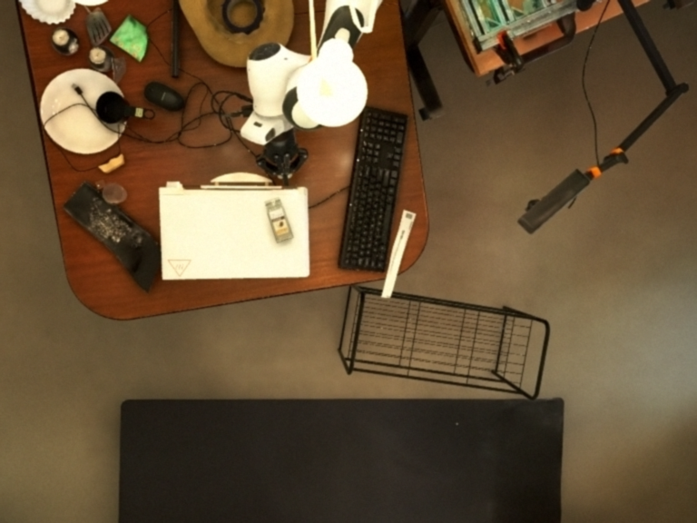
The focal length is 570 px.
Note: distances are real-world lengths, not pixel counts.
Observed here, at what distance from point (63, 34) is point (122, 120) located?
0.848 ft

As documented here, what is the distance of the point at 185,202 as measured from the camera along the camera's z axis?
1.366 metres

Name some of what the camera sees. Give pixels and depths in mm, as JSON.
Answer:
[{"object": "white toaster oven", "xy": [210, 217], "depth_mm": 1374}, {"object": "white packet", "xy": [393, 267], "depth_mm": 1629}, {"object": "black wire rack", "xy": [541, 369], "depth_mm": 2059}, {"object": "black keyboard", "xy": [362, 204], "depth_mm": 1594}, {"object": "slotted turner", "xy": [93, 17], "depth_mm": 1505}, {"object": "white plate", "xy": [71, 123], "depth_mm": 1517}]

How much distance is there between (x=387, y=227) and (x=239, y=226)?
441 mm

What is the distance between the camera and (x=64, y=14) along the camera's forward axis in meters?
1.490

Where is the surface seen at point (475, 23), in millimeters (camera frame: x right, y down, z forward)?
(337, -635, 1512)

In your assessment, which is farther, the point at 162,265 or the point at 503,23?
the point at 503,23

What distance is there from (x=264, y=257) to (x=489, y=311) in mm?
1064

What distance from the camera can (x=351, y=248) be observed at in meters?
1.597

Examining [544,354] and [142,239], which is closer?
[142,239]

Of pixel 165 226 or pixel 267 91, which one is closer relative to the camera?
pixel 267 91

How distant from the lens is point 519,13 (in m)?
1.532

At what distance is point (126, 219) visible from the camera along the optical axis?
1.543 metres

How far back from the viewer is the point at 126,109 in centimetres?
146.3

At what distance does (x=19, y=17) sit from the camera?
1500mm

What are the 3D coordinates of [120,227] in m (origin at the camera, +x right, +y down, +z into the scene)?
(-0.620, -0.092, 1.541)

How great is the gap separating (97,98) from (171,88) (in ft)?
0.658

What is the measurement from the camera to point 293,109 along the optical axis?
1.115 m
